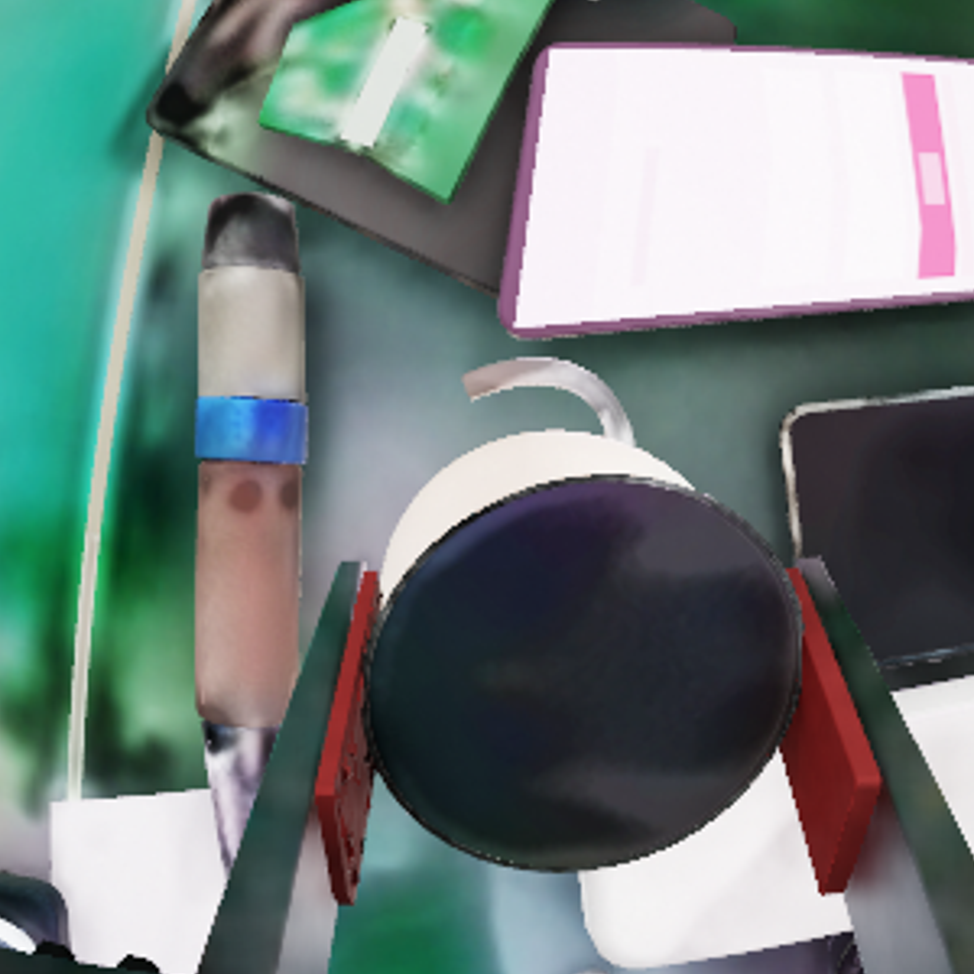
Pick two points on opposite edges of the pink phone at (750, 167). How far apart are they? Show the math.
True size ≈ 7.6 cm
Opposite edges: (739, 46), (764, 317)
Size in the image = √((764 - 739)² + (317 - 46)²) = 272 px
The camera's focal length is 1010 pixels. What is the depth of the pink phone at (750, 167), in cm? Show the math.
Distance = focal length × true size / size in the image = 1010 × 7.6 / 272 = 28.2 cm
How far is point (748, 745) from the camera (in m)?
0.119
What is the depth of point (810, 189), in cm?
26.9
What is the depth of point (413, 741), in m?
0.115
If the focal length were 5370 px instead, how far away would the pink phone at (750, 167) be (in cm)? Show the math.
Distance = focal length × true size / size in the image = 5370 × 7.6 / 272 = 150.0 cm
